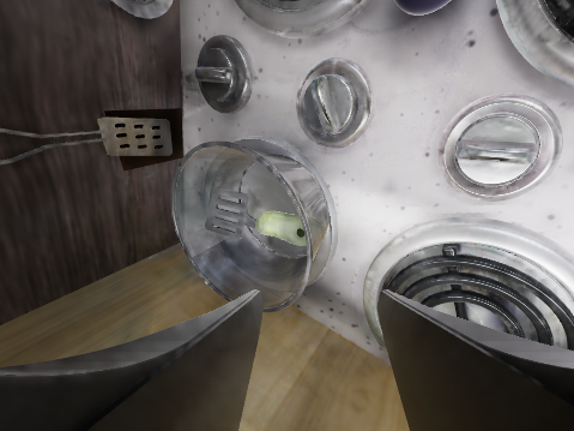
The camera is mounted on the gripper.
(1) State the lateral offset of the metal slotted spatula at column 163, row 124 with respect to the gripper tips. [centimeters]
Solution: 12.2 cm left
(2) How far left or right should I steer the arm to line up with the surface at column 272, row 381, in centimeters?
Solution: 3.1 cm left
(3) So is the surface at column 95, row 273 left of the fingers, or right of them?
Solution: left
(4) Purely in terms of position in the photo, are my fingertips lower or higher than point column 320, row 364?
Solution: higher
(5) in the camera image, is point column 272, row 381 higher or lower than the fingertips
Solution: lower
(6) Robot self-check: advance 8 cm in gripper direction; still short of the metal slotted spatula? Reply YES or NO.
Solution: YES
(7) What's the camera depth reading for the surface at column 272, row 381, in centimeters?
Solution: 19.7 cm
